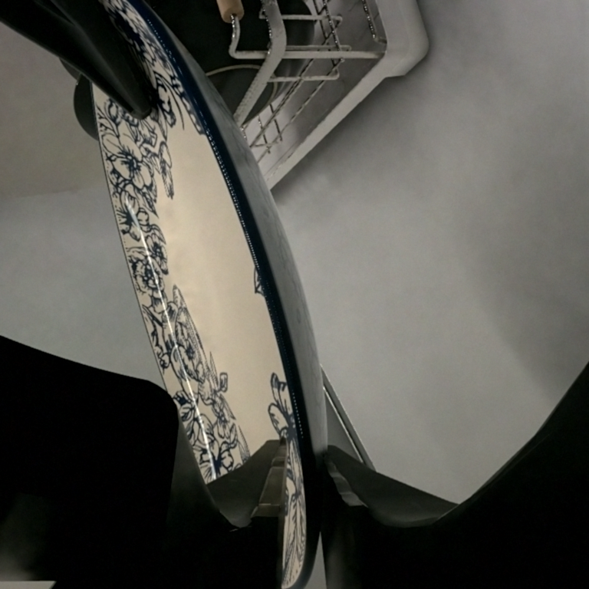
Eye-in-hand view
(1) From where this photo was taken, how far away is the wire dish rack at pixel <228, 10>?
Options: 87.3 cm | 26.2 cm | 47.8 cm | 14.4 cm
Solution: 26.2 cm
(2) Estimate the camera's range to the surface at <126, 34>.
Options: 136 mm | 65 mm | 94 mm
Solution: 136 mm
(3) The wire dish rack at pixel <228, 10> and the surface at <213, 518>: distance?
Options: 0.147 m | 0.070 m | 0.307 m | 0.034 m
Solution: 0.307 m
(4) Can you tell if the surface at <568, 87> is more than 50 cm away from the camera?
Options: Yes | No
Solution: No
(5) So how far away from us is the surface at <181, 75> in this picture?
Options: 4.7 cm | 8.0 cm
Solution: 8.0 cm
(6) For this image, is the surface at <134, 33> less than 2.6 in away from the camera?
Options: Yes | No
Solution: No
